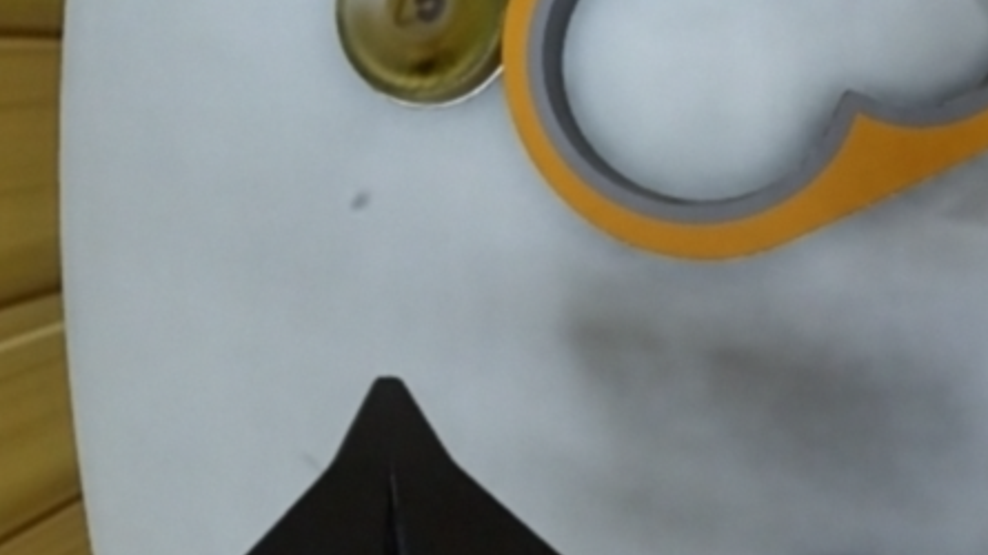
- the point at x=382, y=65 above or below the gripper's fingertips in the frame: above
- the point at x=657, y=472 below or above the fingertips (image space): below
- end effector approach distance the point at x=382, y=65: 9.9 centimeters
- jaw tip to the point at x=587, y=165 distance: 7.4 centimeters
